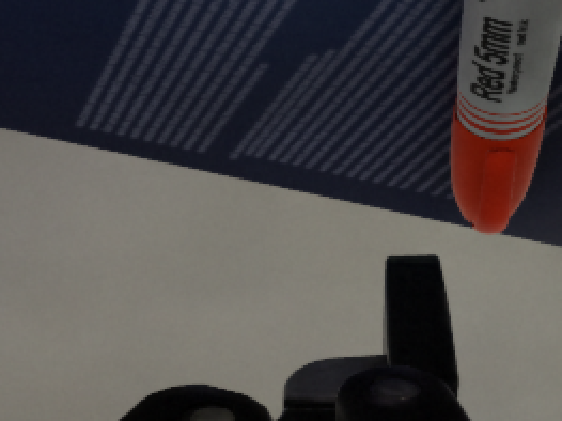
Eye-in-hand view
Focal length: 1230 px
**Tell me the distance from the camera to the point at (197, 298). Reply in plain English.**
Approximately 0.577 metres.

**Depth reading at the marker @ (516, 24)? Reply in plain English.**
That's 0.244 metres.

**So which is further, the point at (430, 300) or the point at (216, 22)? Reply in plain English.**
Probably the point at (216, 22).

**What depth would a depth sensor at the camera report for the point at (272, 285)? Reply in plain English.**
It's roughly 0.565 metres from the lens.

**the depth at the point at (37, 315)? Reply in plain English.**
About 0.606 metres.

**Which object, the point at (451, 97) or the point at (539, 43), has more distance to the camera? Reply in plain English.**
Probably the point at (451, 97).

